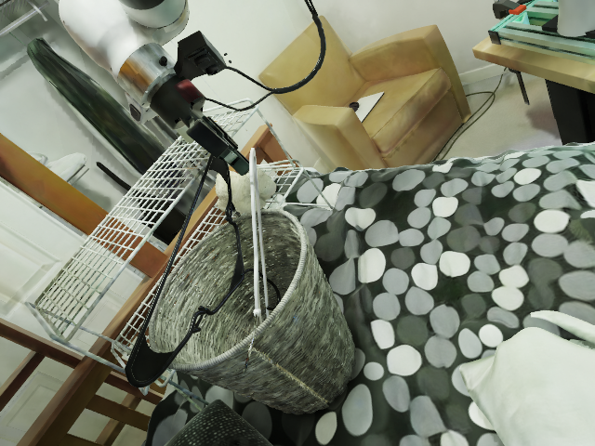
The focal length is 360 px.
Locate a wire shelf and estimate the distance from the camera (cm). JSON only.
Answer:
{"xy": [68, 344], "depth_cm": 52.8}

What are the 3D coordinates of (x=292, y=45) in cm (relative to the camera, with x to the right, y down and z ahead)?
(-3.1, -108.7, 218.2)

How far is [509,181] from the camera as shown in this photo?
0.657 m

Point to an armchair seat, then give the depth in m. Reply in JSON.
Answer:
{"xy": [415, 96], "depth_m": 1.829}

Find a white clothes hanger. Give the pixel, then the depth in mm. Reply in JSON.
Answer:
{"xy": [252, 156], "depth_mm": 532}

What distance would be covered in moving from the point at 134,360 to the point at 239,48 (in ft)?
6.889

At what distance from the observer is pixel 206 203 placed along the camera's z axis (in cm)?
110.3

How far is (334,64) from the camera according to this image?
2.239 m

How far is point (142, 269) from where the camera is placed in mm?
972

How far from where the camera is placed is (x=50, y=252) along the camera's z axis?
4.926 ft

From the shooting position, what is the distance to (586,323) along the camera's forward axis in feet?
1.317

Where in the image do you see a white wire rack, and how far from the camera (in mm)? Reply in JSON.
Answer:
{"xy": [302, 170], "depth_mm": 849}

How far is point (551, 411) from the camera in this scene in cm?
35.6

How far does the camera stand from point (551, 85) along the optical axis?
824mm

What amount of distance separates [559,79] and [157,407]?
1.162 meters

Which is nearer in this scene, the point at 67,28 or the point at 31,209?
the point at 67,28

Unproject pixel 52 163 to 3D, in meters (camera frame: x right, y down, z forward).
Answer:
(-1.216, -0.293, 1.774)

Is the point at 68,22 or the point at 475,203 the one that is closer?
the point at 68,22

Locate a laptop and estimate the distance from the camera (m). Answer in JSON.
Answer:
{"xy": [370, 104], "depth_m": 2.088}

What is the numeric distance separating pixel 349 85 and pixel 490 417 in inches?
86.10

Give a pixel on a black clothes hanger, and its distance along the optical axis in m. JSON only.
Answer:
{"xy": [150, 371], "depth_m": 0.424}

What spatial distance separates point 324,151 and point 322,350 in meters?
1.753

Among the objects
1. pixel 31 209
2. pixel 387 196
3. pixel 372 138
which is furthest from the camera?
pixel 372 138
